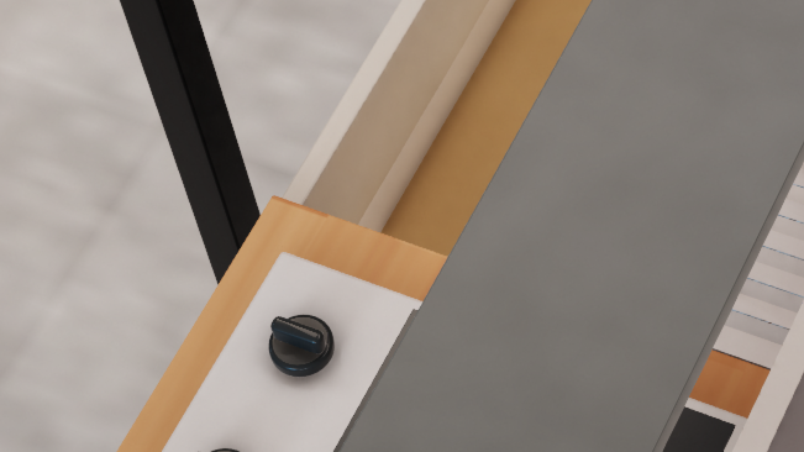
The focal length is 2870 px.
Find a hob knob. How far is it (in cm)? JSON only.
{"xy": [293, 340], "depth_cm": 132.6}
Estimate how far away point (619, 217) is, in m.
1.052
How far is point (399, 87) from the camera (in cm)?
148.4
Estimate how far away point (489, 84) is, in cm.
157.1
